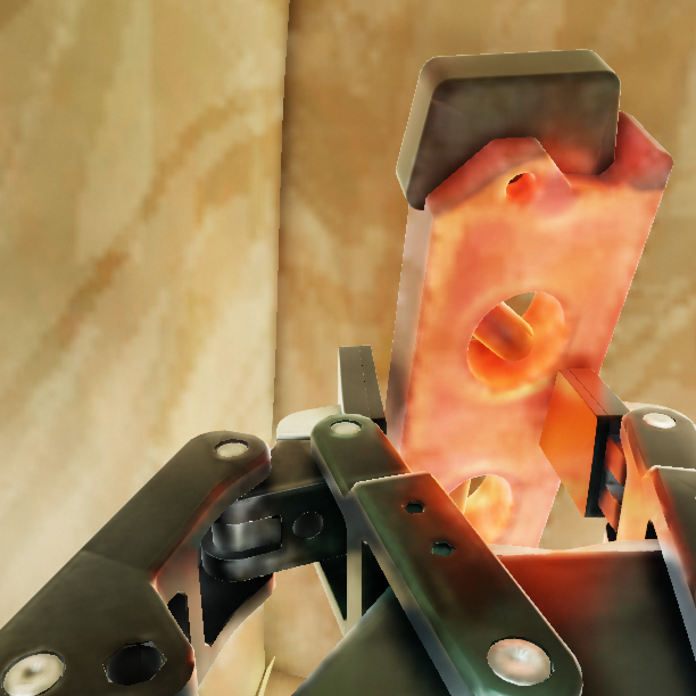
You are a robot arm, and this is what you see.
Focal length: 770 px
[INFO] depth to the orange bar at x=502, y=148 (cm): 12.4
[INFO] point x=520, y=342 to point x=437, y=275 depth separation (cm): 2.3
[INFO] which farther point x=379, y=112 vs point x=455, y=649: point x=379, y=112
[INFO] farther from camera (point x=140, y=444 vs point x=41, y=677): point x=140, y=444
